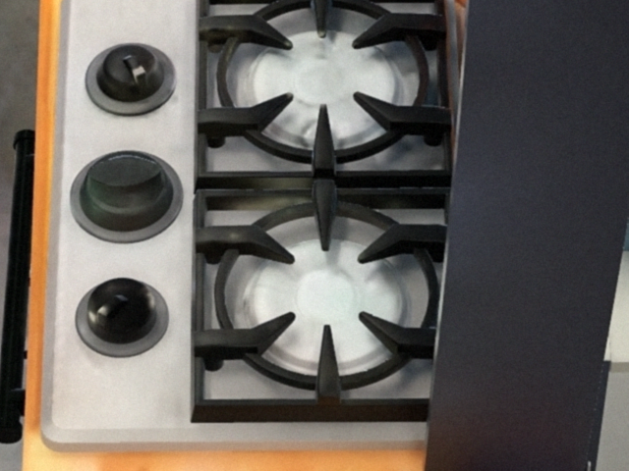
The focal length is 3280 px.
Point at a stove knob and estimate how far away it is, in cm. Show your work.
Position in the image: (136, 202)
Edge pixels: (78, 191), (173, 191)
Size in pixels = 173 - 78 = 95 px
Real size ≈ 5.0 cm
Distance = focal length × real size / size in pixels = 3280 × 5.0 / 95 = 172.6 cm
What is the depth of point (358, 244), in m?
1.71
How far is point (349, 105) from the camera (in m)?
1.75
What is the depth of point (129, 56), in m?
1.77
